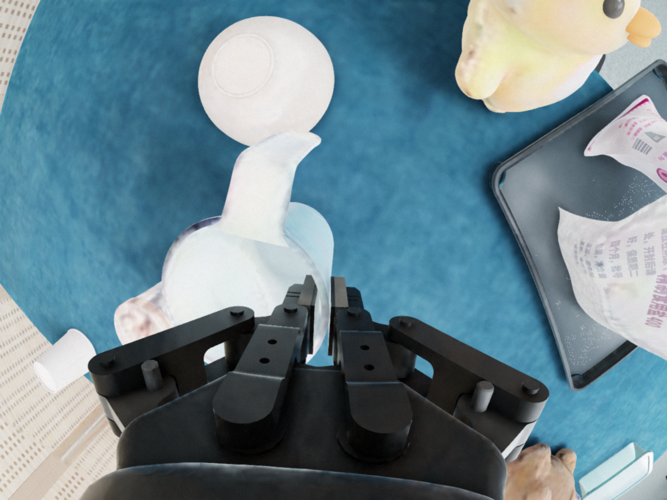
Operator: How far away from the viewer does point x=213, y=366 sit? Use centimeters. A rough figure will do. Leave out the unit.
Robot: 11
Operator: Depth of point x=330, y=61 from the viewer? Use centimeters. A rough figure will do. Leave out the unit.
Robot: 24
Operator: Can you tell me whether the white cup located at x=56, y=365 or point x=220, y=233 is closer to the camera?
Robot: point x=220, y=233
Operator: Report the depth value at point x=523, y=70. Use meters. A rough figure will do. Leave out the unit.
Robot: 0.15
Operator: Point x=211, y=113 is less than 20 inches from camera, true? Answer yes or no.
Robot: Yes
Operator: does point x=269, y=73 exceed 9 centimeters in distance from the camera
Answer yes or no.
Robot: Yes
